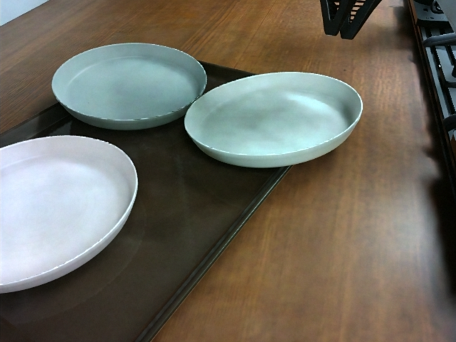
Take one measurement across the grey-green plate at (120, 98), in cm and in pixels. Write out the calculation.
True size ≈ 18.5 cm
Opposite edges: (52, 86), (205, 86)
Apparent size = 205 − 52 = 153 px
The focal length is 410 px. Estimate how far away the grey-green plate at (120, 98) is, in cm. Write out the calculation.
Distance = focal length × true size / apparent size = 410 × 18.5 / 153 = 49.6 cm
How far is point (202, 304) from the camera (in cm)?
29.1
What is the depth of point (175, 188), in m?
0.385
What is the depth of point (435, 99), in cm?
48.8
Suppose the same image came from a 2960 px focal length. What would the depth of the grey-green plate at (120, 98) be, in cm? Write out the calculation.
Distance = focal length × true size / apparent size = 2960 × 18.5 / 153 = 357.9 cm
